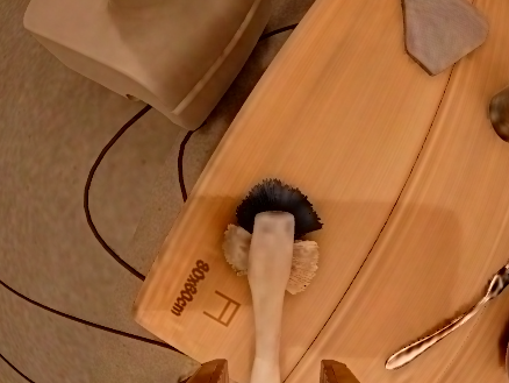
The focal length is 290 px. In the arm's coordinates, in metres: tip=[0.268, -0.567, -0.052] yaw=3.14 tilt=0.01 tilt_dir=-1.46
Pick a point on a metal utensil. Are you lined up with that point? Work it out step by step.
Metal utensil: at (496, 283)
Going straight down, the gripper lands at: (275, 341)
Error right in the picture: about 0.216 m
Error up in the picture: about 0.018 m
Picture right, in the arm's axes = (cos(yaw), sin(yaw)) = (cos(3.14), sin(3.14)) = (-1.000, 0.002)
Picture up, in the arm's axes = (-sin(yaw), cos(yaw)) = (-0.002, -1.000)
Move = error right * picture right + error up * picture up = 0.216 * (-1.000, 0.002) + 0.018 * (-0.002, -1.000) = (-0.216, -0.018) m
New position = tip + move = (0.268, -0.567) + (-0.216, -0.018) = (0.052, -0.585) m
Length of the move = sqrt((-0.216)^2 + (-0.018)^2) = 0.217 m
Lined up (within 0.02 m)? 0.217 >= 0.02, so no
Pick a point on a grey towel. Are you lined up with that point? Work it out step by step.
Grey towel: at (445, 27)
Going straight down, the gripper lands at: (275, 341)
Error right in the picture: about 0.169 m
Error up in the picture: about 0.270 m
Picture right, in the arm's axes = (cos(yaw), sin(yaw)) = (cos(3.14), sin(3.14)) = (-1.000, 0.002)
Picture up, in the arm's axes = (-sin(yaw), cos(yaw)) = (-0.002, -1.000)
Move = error right * picture right + error up * picture up = 0.169 * (-1.000, 0.002) + 0.270 * (-0.002, -1.000) = (-0.170, -0.270) m
New position = tip + move = (0.268, -0.567) + (-0.170, -0.270) = (0.098, -0.837) m
Length of the move = sqrt((-0.170)^2 + (-0.270)^2) = 0.319 m
Lined up (within 0.02 m)? 0.319 >= 0.02, so no
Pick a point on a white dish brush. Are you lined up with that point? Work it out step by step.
White dish brush: at (258, 226)
Going straight down, the gripper lands at: (275, 341)
Error right in the picture: about -0.010 m
Error up in the picture: about 0.086 m
Picture right, in the arm's axes = (cos(yaw), sin(yaw)) = (cos(3.14), sin(3.14)) = (-1.000, 0.002)
Picture up, in the arm's axes = (-sin(yaw), cos(yaw)) = (-0.002, -1.000)
Move = error right * picture right + error up * picture up = -0.010 * (-1.000, 0.002) + 0.086 * (-0.002, -1.000) = (0.010, -0.086) m
New position = tip + move = (0.268, -0.567) + (0.010, -0.086) = (0.278, -0.653) m
Length of the move = sqrt(0.010^2 + (-0.086)^2) = 0.087 m
Lined up (within 0.02 m)? 0.087 >= 0.02, so no
